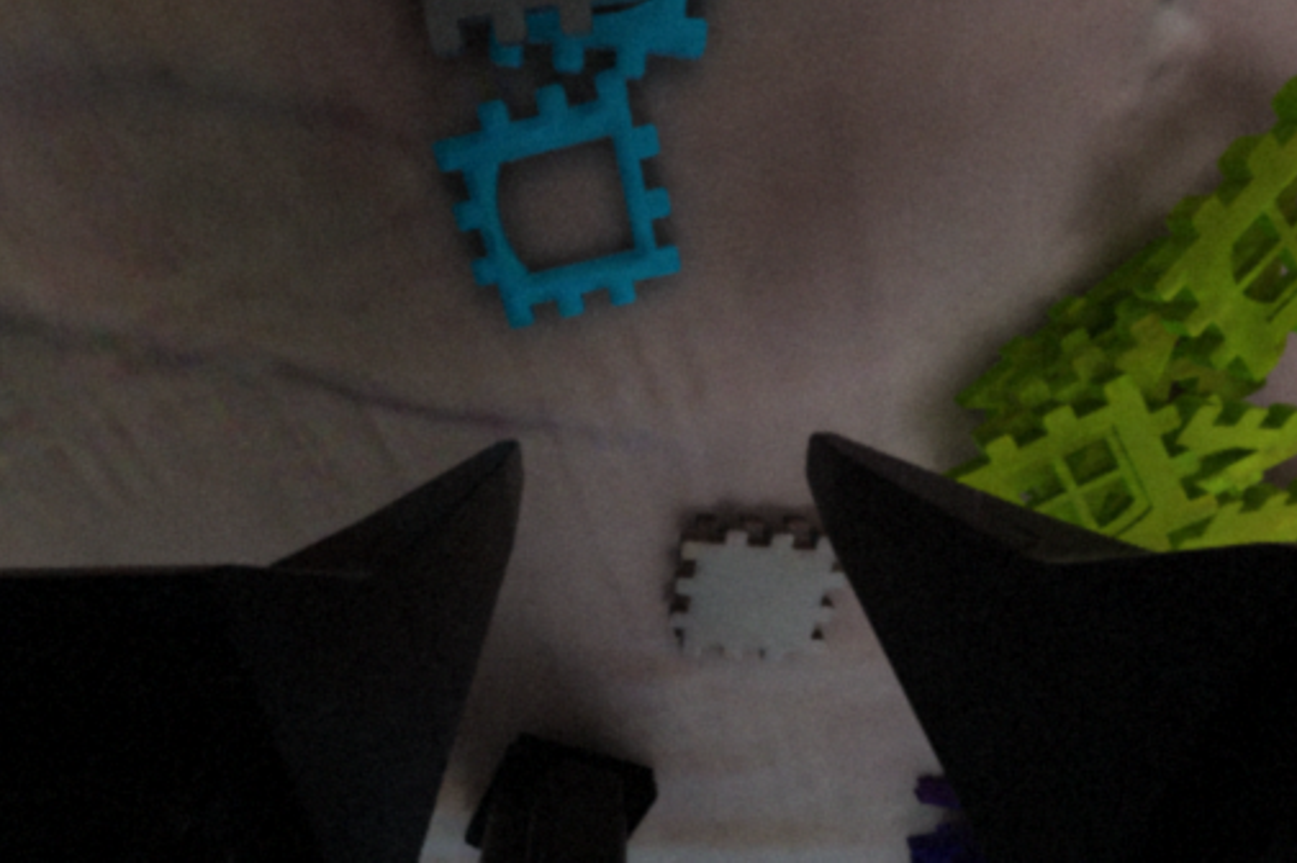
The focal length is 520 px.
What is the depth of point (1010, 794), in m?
0.062
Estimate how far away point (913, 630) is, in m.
0.077
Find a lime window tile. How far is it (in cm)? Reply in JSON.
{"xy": [1252, 186], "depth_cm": 10.9}
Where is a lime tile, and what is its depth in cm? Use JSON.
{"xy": [1087, 360], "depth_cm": 12.9}
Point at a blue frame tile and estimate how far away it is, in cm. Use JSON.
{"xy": [589, 122], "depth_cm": 12.4}
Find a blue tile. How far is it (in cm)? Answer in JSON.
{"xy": [640, 39], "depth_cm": 11.8}
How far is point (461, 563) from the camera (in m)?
0.078
